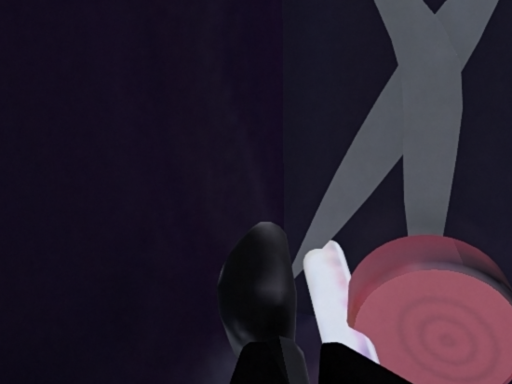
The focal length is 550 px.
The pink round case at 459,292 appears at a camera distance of 14 cm.
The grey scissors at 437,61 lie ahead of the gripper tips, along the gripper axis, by 8 cm.
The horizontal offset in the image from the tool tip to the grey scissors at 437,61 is 5 cm to the right.
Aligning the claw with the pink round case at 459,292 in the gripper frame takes 6 cm to the right and 2 cm down.
